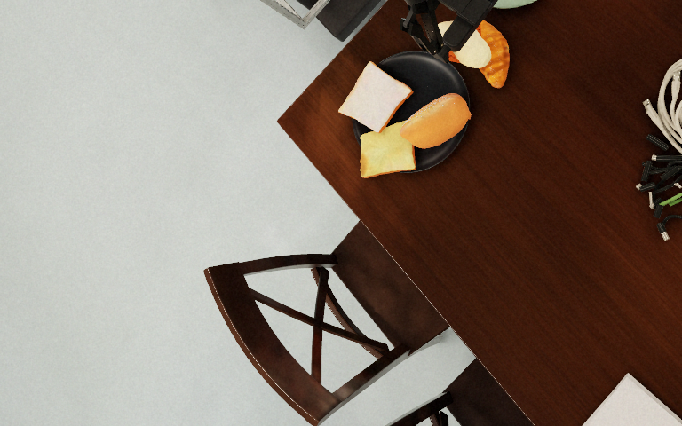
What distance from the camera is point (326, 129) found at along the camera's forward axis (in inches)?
58.01

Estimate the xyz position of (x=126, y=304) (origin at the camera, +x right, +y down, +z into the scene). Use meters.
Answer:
(-0.843, 0.361, 2.622)

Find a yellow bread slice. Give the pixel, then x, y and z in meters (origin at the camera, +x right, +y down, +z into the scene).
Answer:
[397, 152], at (0.116, -0.125, 1.376)

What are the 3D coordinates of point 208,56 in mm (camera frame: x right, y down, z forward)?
(-502, -592, 2522)

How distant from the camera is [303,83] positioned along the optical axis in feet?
7.726

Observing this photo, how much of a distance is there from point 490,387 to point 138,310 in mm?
1499

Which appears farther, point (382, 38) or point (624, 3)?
point (382, 38)

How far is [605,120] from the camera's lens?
1.245 m

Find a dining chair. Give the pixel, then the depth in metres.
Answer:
(379, 293), 1.767 metres

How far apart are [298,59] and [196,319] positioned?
1026mm

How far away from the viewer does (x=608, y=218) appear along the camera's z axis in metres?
1.235

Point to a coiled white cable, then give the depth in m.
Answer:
(664, 122), 1.193 m

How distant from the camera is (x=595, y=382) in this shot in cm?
123.1

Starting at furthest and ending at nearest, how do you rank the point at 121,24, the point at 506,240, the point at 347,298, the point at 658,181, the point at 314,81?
the point at 121,24 > the point at 347,298 > the point at 314,81 > the point at 506,240 > the point at 658,181

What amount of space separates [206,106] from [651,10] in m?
1.682

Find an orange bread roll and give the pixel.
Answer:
(440, 120)

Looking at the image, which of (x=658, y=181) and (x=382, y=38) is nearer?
(x=658, y=181)

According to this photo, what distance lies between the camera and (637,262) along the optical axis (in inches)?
47.72

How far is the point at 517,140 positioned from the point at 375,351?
66.2 cm

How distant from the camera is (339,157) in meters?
1.458

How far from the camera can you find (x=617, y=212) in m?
1.229
